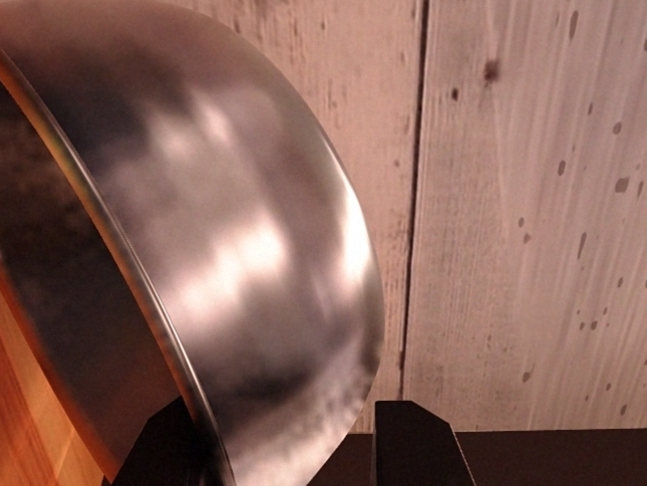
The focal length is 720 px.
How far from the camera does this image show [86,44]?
0.105 metres

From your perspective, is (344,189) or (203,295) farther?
(344,189)

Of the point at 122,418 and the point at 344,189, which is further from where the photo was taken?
the point at 122,418

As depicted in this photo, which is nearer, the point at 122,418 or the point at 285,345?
the point at 285,345

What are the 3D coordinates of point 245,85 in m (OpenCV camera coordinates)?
(-0.012, -0.025, 0.113)

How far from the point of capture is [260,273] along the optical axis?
0.102m

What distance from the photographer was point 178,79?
106mm

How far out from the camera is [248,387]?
102 mm

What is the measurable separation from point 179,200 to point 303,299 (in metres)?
0.024

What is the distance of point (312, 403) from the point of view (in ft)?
0.369

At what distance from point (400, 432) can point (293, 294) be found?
0.026 meters

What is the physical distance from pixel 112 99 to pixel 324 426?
0.199ft

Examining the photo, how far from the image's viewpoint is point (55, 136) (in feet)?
0.295

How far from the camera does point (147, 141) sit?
98mm

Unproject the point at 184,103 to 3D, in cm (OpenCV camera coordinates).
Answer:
(-2.0, -2.0, 10.4)

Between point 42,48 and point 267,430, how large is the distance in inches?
2.50

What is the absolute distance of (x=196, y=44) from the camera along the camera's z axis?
0.375ft
